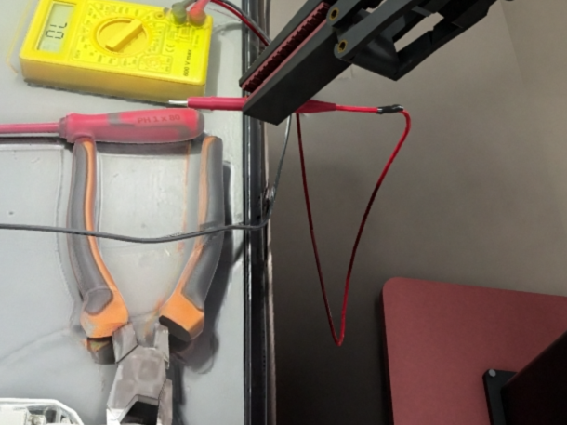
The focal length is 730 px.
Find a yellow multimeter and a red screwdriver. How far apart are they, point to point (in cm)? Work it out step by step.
Yellow multimeter: pixel (132, 60), depth ≈ 49.3 cm
Red screwdriver: pixel (119, 126), depth ≈ 46.0 cm
Gap in the image plane ≈ 4.3 cm
Depth gap = 49.3 − 46.0 = 3.3 cm
Total distance = √(gap in the image plane² + depth gap²) = √(4.3² + 3.3²) = 5.4 cm
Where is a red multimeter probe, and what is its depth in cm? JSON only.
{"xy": [217, 100], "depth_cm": 38.4}
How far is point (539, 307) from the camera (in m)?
1.146
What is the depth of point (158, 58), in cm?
49.7
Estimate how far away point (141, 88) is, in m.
0.492
